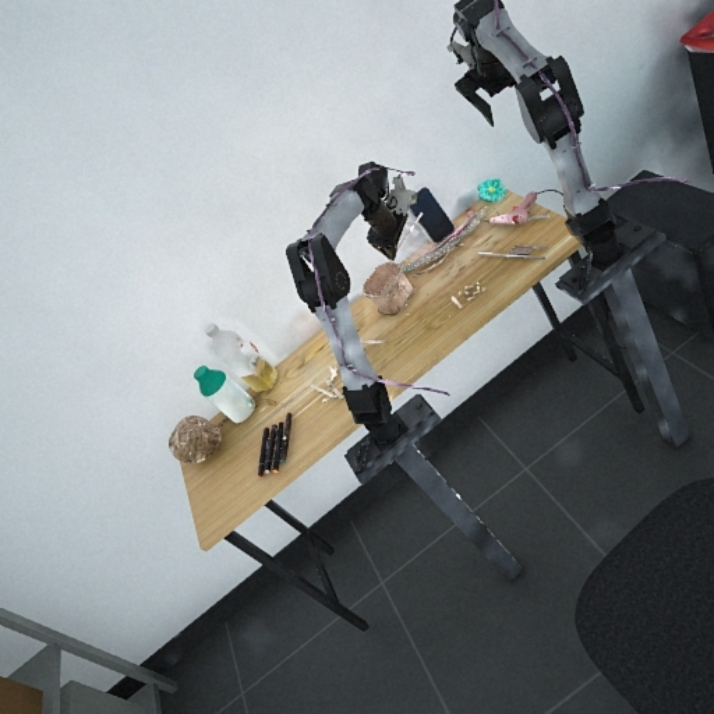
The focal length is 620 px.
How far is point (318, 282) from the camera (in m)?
1.21
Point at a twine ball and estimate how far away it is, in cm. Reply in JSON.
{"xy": [200, 445], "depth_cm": 164.6}
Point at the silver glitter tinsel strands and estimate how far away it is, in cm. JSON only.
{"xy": [472, 225], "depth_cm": 170.8}
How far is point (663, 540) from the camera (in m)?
1.19
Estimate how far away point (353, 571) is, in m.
2.13
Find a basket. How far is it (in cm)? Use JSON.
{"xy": [382, 283], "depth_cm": 169.8}
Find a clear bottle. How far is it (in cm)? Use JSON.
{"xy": [243, 360], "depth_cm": 166.9}
